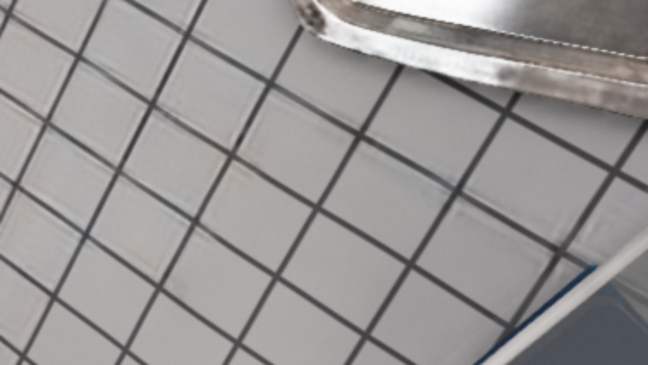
**Question:** Pixel (320, 195) is how far from the camera?
**Answer:** 33.2 centimetres

**Question:** Guess how far pixel (212, 116) is from the lens.
**Answer:** 34.2 centimetres

**Question:** Estimate the camera's range to pixel (540, 216).
**Answer:** 31.1 centimetres

**Question:** how far away is pixel (645, 174) from pixel (540, 216)
**Answer:** 4.2 centimetres

